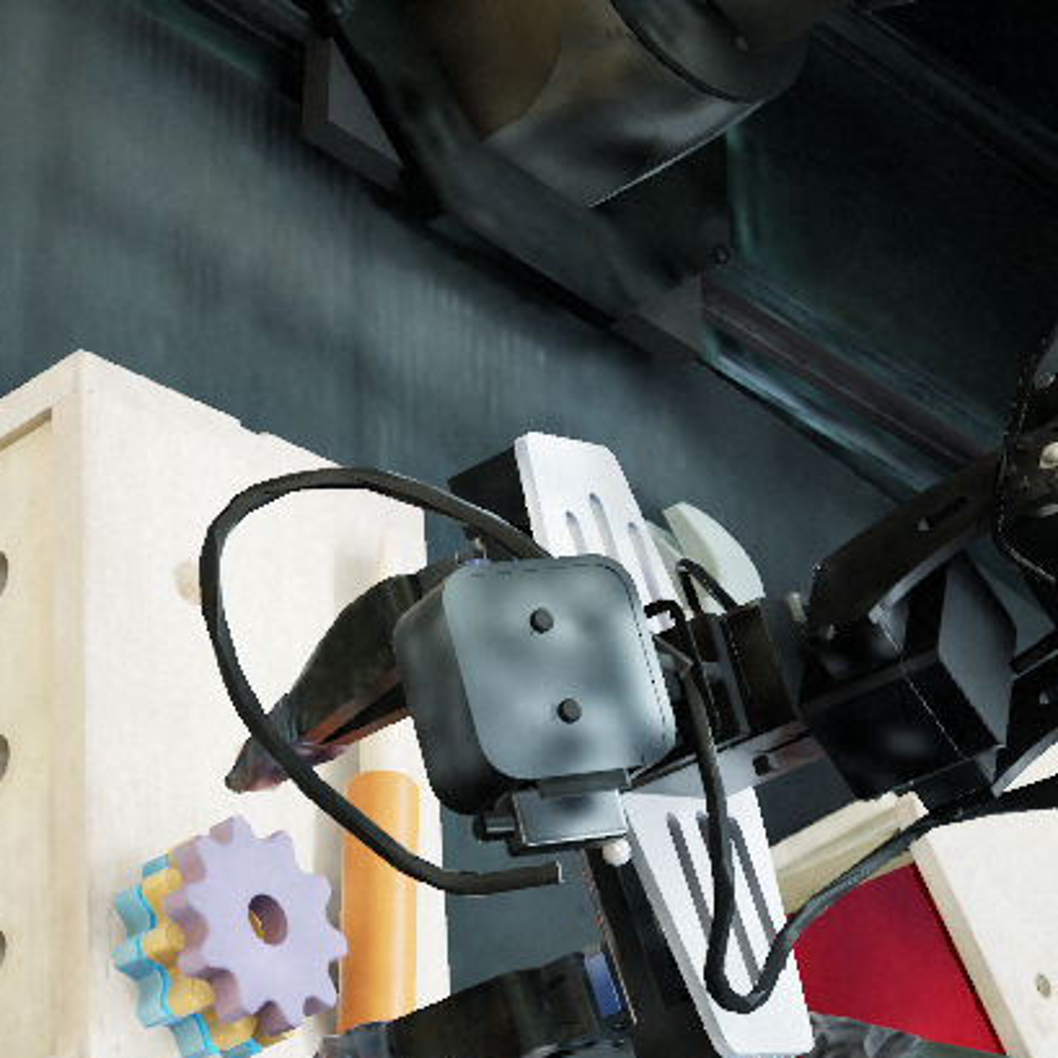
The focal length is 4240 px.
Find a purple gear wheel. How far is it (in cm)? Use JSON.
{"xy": [293, 973], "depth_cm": 103.1}
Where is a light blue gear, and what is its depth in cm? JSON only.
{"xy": [135, 924], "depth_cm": 103.5}
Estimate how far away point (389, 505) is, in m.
1.17
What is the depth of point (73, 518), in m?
1.08
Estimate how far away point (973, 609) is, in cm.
92.2
